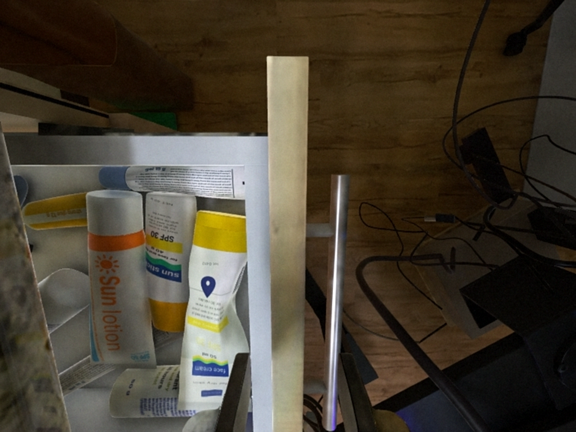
A straight line from the white tube at pixel (127, 279) to the surface at (106, 244) would be 3 centimeters long.
In this photo, of the surface at (274, 166) and the white tube at pixel (127, 279), the one closer to the camera is the surface at (274, 166).
From the lens, the surface at (119, 388) is about 20 centimeters away.
Of the surface at (544, 340) and the surface at (151, 228), the one farther from the camera is the surface at (544, 340).
The depth of the surface at (98, 309) is 18 centimeters.
Measured from the camera, the surface at (48, 115) is 16 centimeters away.
The depth of the surface at (106, 244) is 17 centimeters.
